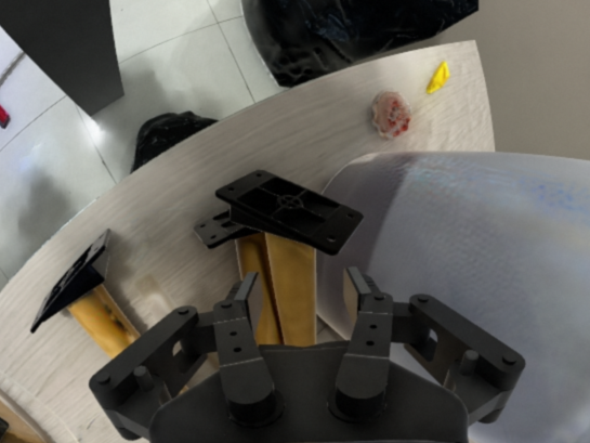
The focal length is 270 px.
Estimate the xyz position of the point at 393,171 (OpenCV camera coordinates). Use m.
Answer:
(0.079, -0.041, 0.204)

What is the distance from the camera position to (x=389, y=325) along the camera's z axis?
0.078 m

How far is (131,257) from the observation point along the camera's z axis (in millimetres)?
179

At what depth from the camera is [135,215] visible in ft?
0.576

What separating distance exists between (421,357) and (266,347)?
0.063 m

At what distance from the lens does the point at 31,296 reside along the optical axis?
0.133m

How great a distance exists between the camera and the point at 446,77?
1.089ft

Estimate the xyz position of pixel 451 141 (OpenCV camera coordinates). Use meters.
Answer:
(0.262, -0.138, 0.386)

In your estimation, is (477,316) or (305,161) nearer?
(477,316)

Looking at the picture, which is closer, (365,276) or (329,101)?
(365,276)

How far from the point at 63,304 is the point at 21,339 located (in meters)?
0.106

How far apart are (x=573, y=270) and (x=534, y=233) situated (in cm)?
2.9

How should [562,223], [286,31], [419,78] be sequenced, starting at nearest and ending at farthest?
[562,223]
[419,78]
[286,31]

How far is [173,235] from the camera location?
0.195 metres

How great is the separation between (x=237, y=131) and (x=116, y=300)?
168 mm

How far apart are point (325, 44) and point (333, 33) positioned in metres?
0.078

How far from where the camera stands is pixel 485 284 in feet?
0.355

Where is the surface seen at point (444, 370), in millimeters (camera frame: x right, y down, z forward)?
(54, 54, 76)

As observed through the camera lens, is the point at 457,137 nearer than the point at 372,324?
No

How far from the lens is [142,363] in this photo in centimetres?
6.9

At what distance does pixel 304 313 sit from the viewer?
19.3 cm

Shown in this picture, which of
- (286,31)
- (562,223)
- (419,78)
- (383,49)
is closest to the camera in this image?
(562,223)

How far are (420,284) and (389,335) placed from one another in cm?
8.3
